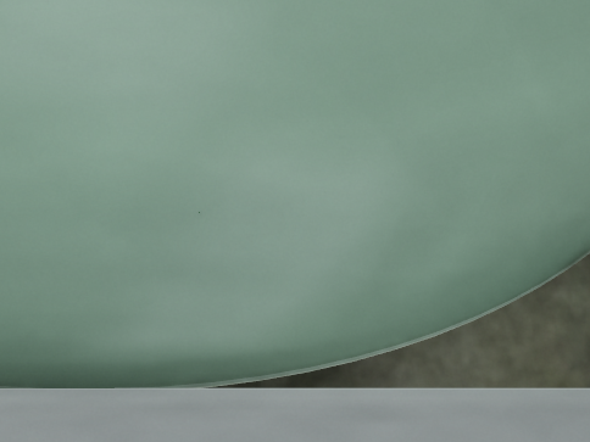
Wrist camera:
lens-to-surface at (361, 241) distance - 8.6cm
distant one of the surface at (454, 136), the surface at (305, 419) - the surface at (454, 136)
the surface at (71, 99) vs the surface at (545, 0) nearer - the surface at (71, 99)
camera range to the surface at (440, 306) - 9.0cm
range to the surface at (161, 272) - 8.0cm
